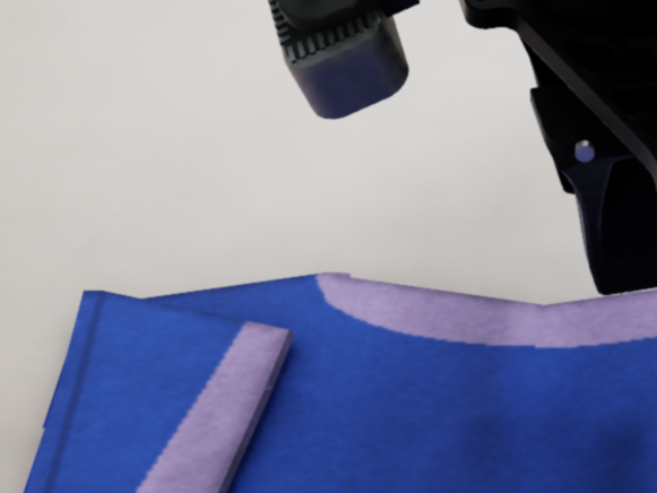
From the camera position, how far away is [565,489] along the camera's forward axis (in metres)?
0.946

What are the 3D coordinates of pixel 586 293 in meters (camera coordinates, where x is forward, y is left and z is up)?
(1.047, -0.071, -0.013)

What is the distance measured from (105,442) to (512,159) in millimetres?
203

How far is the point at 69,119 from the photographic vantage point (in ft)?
3.826

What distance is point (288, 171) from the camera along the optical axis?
3.691 ft

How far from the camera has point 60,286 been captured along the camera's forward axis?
1069 mm

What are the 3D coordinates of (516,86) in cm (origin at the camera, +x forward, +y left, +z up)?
(116.8, -5.8, 4.9)

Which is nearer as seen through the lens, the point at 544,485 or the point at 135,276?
the point at 544,485

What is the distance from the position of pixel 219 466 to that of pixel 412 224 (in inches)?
6.11

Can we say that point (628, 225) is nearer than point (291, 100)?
Yes

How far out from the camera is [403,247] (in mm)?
1078

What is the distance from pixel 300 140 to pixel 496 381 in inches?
6.71

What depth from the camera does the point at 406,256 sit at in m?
1.073

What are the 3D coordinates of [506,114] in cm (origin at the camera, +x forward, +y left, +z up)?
(115.1, -5.4, 4.0)

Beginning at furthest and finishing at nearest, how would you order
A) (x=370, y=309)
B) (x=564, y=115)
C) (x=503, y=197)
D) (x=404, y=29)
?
(x=404, y=29), (x=503, y=197), (x=370, y=309), (x=564, y=115)

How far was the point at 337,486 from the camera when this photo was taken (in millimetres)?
953

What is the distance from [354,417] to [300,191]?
14.3cm

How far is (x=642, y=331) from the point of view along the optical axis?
3.329ft

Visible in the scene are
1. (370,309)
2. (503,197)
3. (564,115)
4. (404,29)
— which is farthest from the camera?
(404,29)

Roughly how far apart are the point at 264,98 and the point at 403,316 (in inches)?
6.27

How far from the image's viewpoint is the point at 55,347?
103.7 cm

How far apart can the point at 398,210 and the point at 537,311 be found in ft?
0.274
